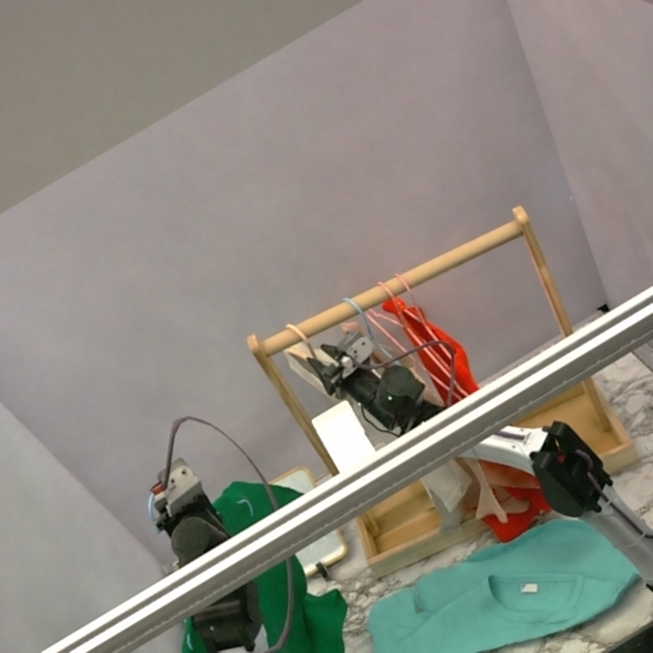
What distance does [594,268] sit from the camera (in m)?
2.303

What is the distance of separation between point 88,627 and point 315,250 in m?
1.224

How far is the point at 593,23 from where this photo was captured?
5.284 feet

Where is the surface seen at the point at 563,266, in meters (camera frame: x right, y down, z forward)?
(0.524, -0.133, 2.272)

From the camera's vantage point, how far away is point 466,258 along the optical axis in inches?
69.43

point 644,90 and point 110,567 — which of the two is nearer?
point 644,90

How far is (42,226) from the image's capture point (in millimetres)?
1847

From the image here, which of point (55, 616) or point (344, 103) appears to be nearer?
point (55, 616)

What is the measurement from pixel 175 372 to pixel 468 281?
2.148 feet

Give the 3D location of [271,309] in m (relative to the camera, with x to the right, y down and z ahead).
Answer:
(-0.112, -0.036, 2.092)

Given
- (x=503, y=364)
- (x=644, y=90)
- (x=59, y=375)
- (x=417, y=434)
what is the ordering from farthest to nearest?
(x=503, y=364) > (x=59, y=375) > (x=644, y=90) > (x=417, y=434)

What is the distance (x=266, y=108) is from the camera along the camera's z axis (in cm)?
186.2

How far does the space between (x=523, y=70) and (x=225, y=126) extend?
0.593 meters

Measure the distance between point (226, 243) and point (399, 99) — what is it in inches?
16.85

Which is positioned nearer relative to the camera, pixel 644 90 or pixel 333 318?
pixel 644 90

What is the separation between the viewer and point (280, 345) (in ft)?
5.919

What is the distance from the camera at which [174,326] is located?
2042mm

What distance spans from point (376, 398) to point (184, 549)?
50.5 centimetres

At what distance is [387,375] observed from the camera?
1650 millimetres

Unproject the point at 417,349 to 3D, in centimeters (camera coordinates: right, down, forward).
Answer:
(14.2, 3.5, 161.1)

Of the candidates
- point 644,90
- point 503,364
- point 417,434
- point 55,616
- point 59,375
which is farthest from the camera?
point 503,364

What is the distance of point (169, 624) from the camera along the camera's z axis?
2.990ft

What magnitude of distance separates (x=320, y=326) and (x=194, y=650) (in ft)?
1.931
